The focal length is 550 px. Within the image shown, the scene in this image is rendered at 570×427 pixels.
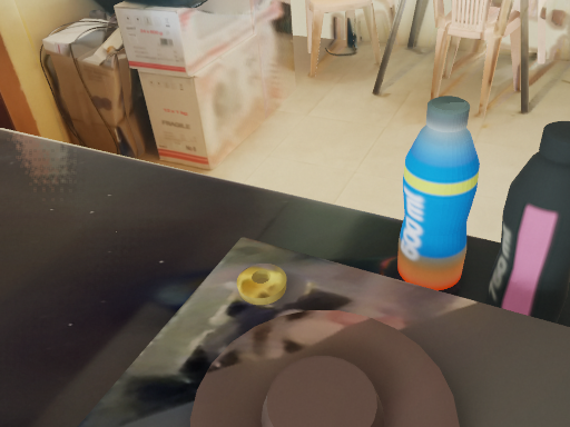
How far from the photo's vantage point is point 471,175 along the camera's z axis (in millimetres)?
472

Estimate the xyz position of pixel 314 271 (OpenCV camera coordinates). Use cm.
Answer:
(2.5, 5.0, 47.2)

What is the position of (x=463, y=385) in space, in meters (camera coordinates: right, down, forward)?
(0.121, 0.117, 0.372)

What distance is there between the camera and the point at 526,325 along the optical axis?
0.409 m

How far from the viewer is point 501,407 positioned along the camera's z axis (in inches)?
14.03

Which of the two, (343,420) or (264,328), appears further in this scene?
(264,328)

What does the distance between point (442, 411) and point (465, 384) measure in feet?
0.128

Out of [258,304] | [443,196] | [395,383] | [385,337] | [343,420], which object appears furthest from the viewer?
[443,196]

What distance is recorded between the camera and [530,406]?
0.356 m

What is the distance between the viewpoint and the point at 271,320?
1.358 feet

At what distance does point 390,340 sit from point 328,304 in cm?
6.6

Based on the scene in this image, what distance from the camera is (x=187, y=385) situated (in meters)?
0.387

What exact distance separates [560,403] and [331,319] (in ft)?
0.527

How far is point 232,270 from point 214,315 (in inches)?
2.08

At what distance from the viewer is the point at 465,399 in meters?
0.363

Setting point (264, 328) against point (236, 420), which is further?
point (264, 328)

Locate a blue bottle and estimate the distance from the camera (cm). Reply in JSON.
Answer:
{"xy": [444, 199], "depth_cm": 47.9}

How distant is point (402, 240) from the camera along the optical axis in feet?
1.777
